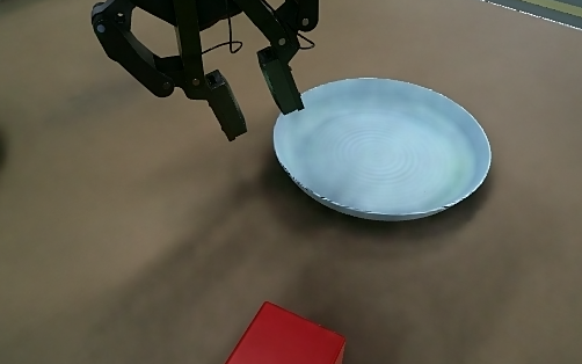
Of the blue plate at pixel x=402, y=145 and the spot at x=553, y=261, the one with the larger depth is the blue plate at pixel x=402, y=145.
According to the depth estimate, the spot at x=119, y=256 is 13.4 inches from the camera.
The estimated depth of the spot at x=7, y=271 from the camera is 13.1 inches.
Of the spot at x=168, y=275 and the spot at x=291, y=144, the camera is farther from the spot at x=291, y=144.
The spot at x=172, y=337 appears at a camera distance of 11.6 inches.
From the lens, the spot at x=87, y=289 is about 12.6 inches away.
